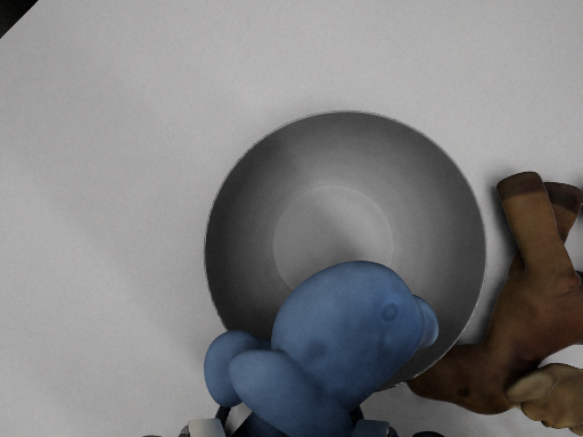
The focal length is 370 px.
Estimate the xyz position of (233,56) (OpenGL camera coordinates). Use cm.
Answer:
(-4.5, 12.7, -28.6)

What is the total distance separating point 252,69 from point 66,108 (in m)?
0.15

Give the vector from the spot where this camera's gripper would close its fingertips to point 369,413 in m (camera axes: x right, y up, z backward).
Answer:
(0.061, -0.051, -0.089)

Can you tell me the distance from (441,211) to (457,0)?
0.17 m

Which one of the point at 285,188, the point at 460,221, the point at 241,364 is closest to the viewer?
the point at 241,364

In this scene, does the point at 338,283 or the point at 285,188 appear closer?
the point at 338,283

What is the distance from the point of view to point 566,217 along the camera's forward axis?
26.4 centimetres

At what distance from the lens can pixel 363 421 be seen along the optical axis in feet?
0.47

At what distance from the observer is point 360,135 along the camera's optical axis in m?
0.25

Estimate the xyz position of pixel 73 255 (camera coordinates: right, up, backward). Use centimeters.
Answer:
(-16.8, -2.9, -28.3)

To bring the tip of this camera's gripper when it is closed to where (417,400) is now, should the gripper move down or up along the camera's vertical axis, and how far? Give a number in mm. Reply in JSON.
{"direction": "down", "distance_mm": 41}

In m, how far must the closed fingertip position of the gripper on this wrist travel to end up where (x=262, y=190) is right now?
0.14

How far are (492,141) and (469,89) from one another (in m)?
0.04

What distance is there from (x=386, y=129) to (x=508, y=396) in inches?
7.15

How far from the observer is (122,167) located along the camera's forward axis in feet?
0.93

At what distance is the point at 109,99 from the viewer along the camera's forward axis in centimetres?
28.5

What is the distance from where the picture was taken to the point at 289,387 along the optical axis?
0.14 m

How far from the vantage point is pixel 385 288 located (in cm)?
15.8

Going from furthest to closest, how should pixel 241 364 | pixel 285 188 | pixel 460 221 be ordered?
pixel 285 188
pixel 460 221
pixel 241 364

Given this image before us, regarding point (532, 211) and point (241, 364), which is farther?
point (532, 211)

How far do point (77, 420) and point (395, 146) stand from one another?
312mm

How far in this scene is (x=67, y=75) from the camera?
28.5 centimetres

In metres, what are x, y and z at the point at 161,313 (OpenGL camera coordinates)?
(-0.101, -0.073, -0.282)

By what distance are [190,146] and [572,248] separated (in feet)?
1.01

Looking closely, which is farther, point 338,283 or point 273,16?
point 273,16

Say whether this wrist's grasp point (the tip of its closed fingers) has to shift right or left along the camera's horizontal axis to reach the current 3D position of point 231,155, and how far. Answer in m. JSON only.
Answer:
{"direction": "left", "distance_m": 0.045}

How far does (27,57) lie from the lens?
285 millimetres
